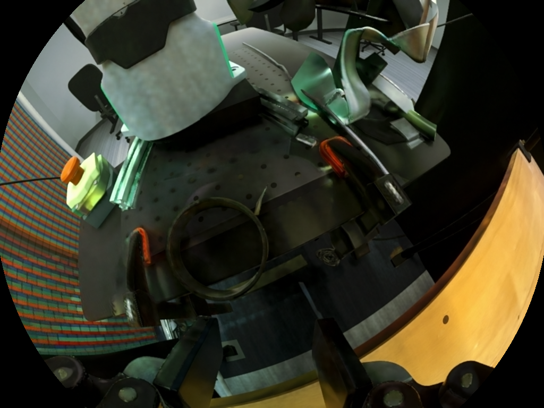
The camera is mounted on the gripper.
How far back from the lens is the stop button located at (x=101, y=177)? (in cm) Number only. 18.5
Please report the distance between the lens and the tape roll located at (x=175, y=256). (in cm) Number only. 14.5
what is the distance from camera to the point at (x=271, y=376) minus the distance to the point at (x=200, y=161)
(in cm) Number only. 49.0
